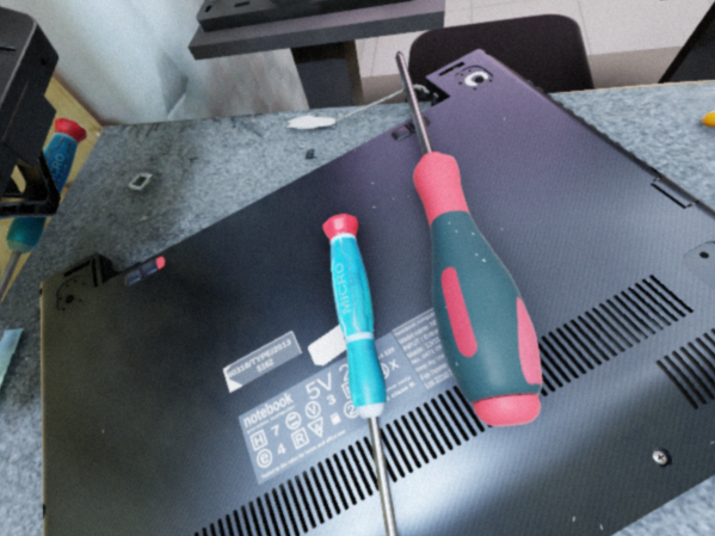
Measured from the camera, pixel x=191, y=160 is 230 mm away.
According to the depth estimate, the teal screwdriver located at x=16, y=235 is 160 mm from the camera.
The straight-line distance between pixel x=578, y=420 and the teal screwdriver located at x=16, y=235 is 264 mm.
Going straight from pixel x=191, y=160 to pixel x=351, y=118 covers 118 mm.
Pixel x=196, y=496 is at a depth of 116 mm.
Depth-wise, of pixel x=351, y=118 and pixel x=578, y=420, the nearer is pixel x=578, y=420.
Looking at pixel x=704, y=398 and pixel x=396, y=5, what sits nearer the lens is pixel x=704, y=398.
